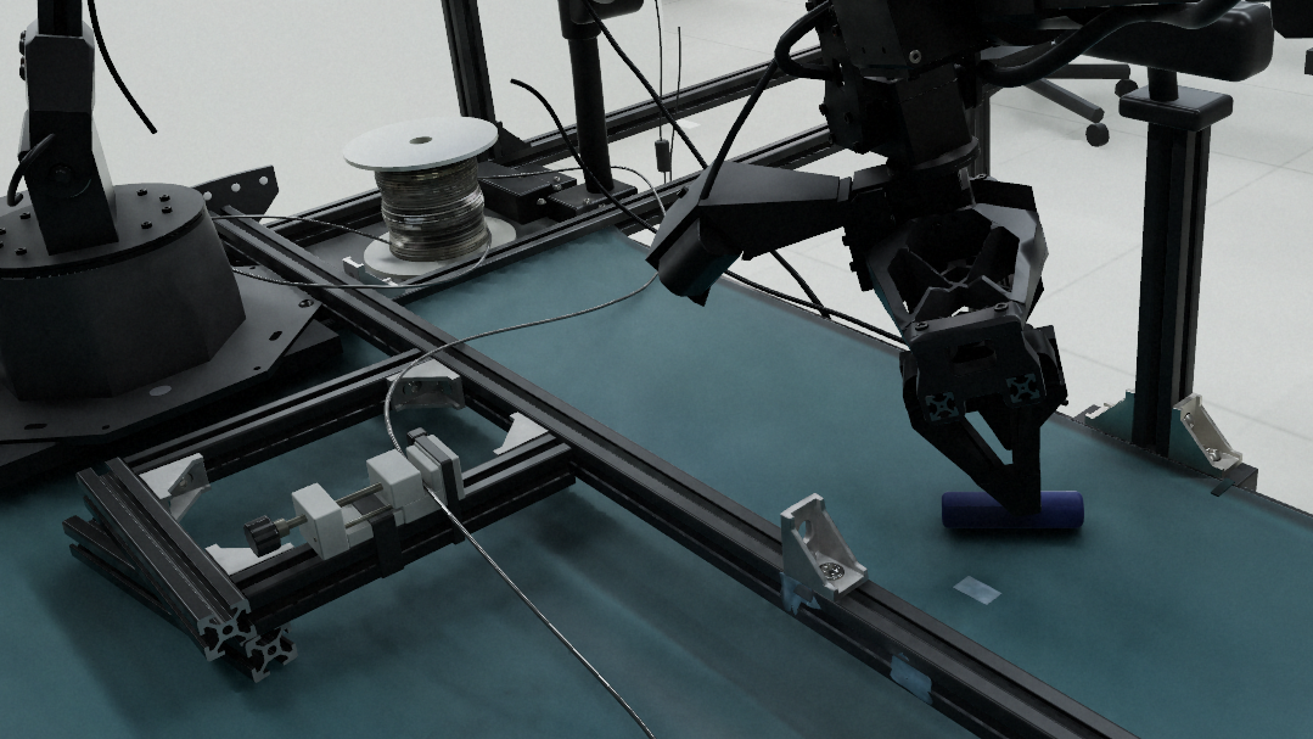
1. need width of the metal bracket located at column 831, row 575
2.6 cm
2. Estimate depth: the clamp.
55.2 cm
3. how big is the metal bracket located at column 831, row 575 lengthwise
3.8 cm
